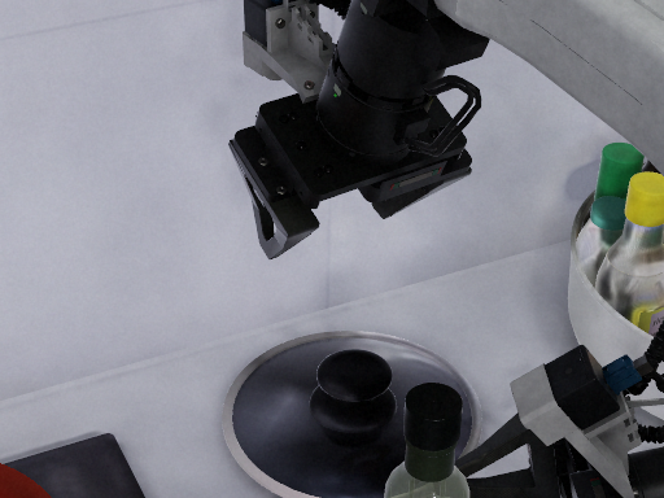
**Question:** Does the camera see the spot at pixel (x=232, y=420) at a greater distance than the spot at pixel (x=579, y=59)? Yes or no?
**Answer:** Yes

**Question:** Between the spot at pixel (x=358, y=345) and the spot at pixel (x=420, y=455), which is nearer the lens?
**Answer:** The spot at pixel (x=420, y=455)

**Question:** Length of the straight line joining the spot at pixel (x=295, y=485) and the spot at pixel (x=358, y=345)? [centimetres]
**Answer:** 15.7 cm

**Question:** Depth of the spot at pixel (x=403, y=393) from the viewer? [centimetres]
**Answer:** 106.2 cm

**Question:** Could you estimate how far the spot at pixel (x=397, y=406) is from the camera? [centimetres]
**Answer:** 104.8 cm

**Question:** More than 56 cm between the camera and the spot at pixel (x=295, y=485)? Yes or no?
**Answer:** Yes

